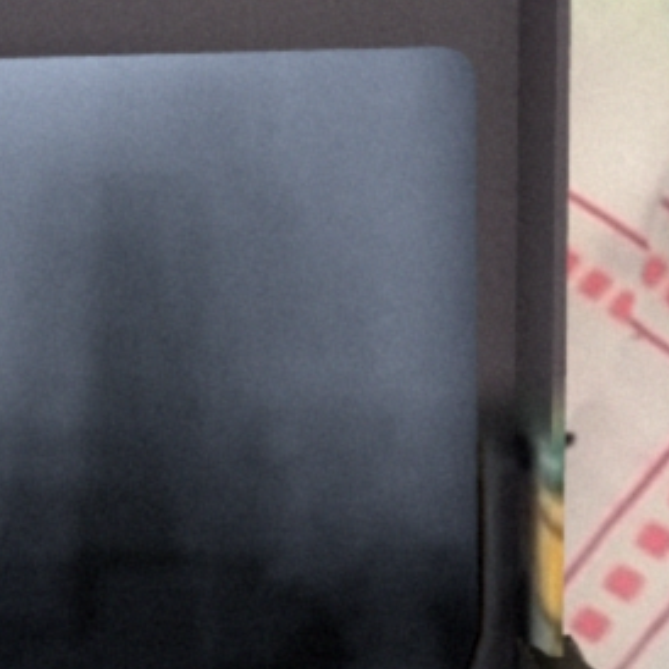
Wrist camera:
Input: How far off is the surface at <489, 499> from whoever took this picture? (Unit: centimeters) Leave out the unit.
Output: 9.7
Input: What's the length of the vector from the surface at <557, 140> to the surface at <177, 286>? (Unit: centimeters) Leave out the unit.
Output: 3.6
Input: Estimate the distance between the camera and the surface at <267, 479>. (Unit: centimeters) Leave out the unit.
Output: 9.2
Input: Length of the straight line joining the surface at <59, 374> and the surface at <10, 52>? (Unit: centimeters) Leave out the unit.
Output: 3.0
Input: Depth of the surface at <557, 140> from the viewer? (Unit: centimeters) Leave out the unit.
Output: 8.8
